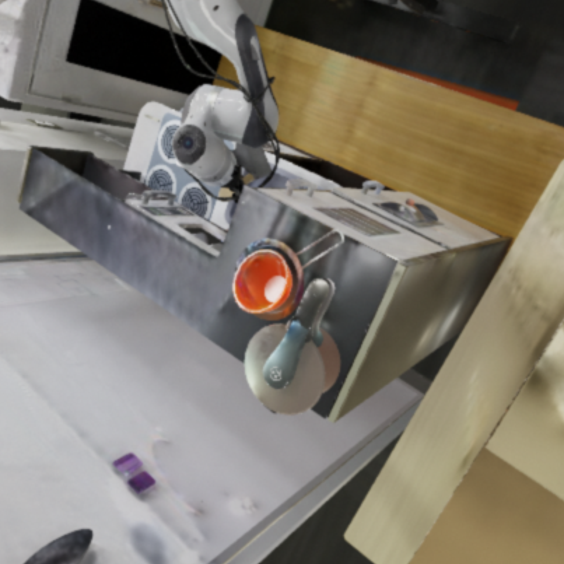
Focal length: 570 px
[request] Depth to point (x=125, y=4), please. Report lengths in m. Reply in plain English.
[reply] Approximately 1.71 m.
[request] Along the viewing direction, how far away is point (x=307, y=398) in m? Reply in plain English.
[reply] About 0.85 m from the camera.
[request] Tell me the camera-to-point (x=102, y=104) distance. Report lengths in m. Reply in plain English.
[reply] Its depth is about 1.82 m.
